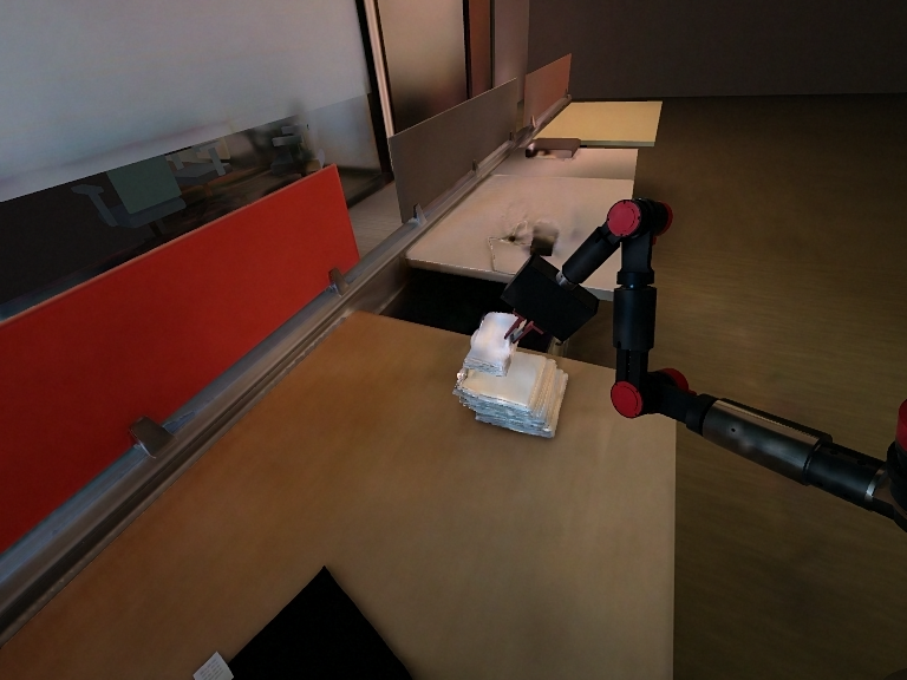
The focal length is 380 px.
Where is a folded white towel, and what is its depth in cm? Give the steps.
Pixel: (487, 344)
Edges: (471, 344), (511, 360)
Span in pixels = √((511 - 471)² + (360 - 344)²) = 43 px
True span ≈ 8.8 cm
Distance = focal length × true span / span in pixels = 380 × 8.8 / 43 = 77.8 cm
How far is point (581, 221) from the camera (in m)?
1.545
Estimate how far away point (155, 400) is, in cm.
77.1
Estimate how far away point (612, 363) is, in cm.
196.8
